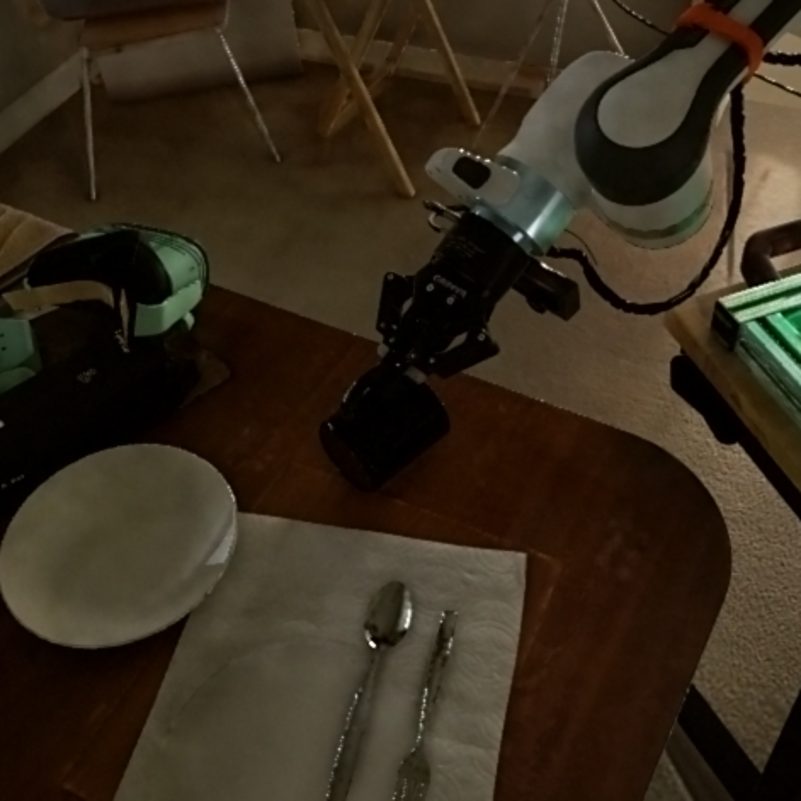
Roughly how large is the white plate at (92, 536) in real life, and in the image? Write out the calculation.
Real size: about 21.9 cm
Opposite edges: (5, 602), (230, 489)
Apparent size = sqrt((230 - 5)^2 + (602 - 489)^2) = 252 px
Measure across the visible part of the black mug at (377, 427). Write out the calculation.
Real size: about 11.8 cm
Opposite edges: (333, 463), (428, 386)
Apparent size = sqrt((428 - 333)^2 + (463 - 386)^2) = 122 px
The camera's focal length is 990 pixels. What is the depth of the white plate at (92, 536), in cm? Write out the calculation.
Distance from the camera = focal length * real size / apparent size = 990 * 21.9 / 252 = 86.0 cm
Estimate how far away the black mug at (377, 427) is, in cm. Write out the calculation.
Distance from the camera = focal length * real size / apparent size = 990 * 11.8 / 122 = 95.8 cm
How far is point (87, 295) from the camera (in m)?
1.028
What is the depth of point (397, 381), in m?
0.868
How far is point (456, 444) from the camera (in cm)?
97.1
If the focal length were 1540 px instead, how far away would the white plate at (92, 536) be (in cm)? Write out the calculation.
Distance from the camera = focal length * real size / apparent size = 1540 * 21.9 / 252 = 133.8 cm
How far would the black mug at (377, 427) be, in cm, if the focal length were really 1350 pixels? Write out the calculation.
Distance from the camera = focal length * real size / apparent size = 1350 * 11.8 / 122 = 130.6 cm
